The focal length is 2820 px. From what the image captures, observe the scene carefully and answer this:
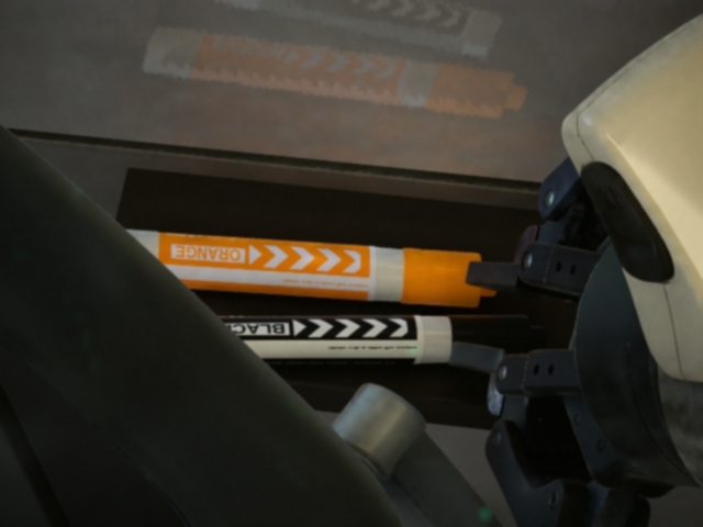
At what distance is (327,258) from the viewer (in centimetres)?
87.9

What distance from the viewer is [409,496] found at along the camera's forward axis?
0.809 metres

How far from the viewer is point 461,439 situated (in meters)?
1.100

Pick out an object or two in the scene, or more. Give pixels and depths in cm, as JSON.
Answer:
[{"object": "orange marker", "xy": [226, 261], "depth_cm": 88.3}]

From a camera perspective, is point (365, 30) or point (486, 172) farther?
point (486, 172)

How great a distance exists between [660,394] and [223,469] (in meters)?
0.145

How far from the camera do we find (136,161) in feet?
3.006

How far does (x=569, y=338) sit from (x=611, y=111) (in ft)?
0.823

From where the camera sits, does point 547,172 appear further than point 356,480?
Yes

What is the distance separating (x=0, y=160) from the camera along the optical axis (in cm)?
67.3

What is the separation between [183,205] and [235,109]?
53mm

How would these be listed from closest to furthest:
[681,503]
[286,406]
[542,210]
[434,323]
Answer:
[286,406]
[542,210]
[434,323]
[681,503]

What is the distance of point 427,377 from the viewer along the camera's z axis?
0.879 m

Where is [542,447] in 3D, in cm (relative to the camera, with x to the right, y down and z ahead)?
(5.4, 5.2, 79.7)

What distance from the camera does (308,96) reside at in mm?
857

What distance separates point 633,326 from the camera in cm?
68.9

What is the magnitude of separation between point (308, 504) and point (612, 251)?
0.120 m

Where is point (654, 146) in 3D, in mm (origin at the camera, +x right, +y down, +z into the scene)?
(68, -26, 637)
